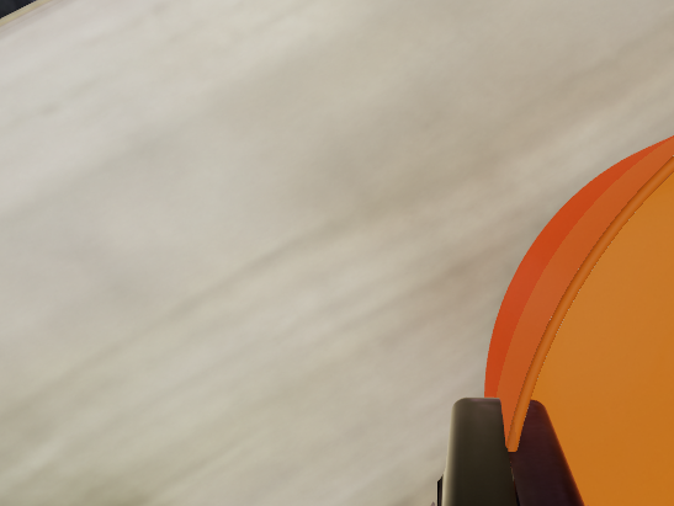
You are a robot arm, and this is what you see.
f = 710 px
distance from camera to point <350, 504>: 13.5 centimetres
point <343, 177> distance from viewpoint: 12.5 centimetres
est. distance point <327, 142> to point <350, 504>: 6.7 centimetres
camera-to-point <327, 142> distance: 12.4 centimetres
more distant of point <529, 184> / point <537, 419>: Point <529, 184>
